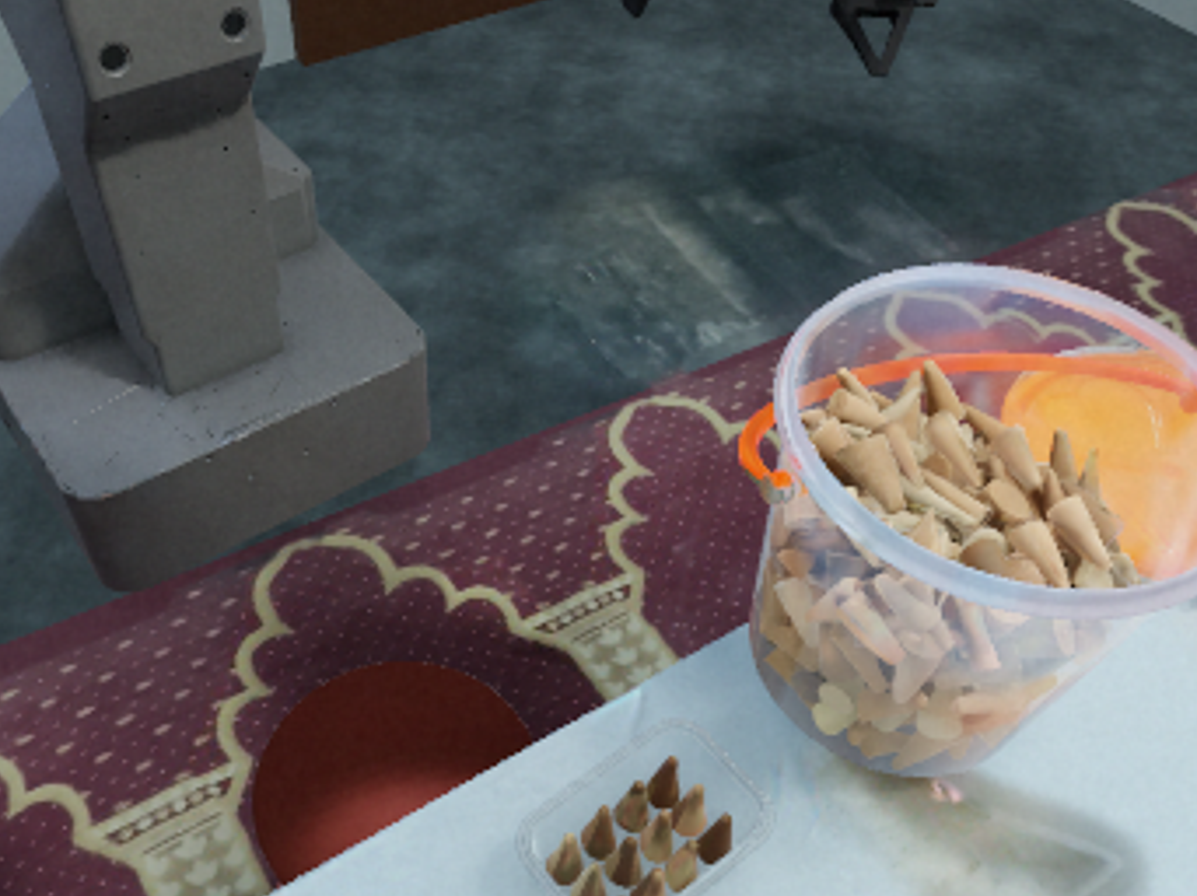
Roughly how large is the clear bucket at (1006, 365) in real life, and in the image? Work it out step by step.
Actual span ~ 25.0 cm
Opposite edges: (752, 652), (1168, 330)
Span in the image = sqrt((1168 - 752)**2 + (652 - 330)**2) = 526 px
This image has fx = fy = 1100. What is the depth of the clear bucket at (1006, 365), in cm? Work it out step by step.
Distance from the camera = focal length * actual span / span in the image = 1100 * 25.0 / 526 = 52.3 cm
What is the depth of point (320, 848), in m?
0.909
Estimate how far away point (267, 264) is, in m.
1.337
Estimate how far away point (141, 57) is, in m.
1.014
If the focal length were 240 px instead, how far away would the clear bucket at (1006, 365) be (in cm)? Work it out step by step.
Distance from the camera = focal length * actual span / span in the image = 240 * 25.0 / 526 = 11.4 cm
